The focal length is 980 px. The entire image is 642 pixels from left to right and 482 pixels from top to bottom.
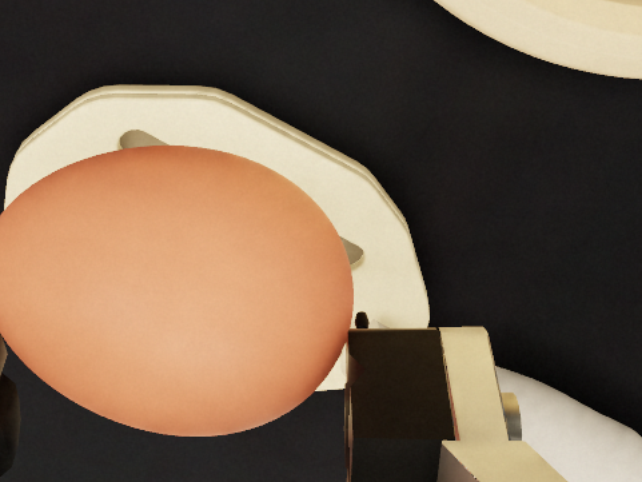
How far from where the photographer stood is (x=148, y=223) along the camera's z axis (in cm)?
9.1

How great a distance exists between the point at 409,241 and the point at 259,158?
0.034 m

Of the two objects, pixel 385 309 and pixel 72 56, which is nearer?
pixel 72 56

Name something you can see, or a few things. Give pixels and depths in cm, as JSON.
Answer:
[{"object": "egg", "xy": [211, 241], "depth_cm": 9.1}]

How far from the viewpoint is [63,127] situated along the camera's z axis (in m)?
0.172

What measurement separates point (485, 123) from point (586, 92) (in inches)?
0.74

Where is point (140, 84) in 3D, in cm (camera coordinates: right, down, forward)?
(-3.2, -2.8, 17.4)

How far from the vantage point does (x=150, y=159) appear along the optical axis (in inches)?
3.83

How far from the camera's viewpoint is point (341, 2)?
0.166 metres

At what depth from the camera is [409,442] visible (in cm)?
9.0

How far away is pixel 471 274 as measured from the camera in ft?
0.664

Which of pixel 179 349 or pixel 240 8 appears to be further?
pixel 240 8

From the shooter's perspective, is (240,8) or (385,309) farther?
(385,309)

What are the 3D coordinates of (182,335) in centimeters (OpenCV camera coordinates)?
(-1.3, 0.9, 9.0)

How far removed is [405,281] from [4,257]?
10.9 cm

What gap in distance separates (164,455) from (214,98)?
0.330ft

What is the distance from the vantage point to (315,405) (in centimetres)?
22.4

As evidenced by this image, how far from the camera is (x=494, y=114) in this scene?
18.0cm
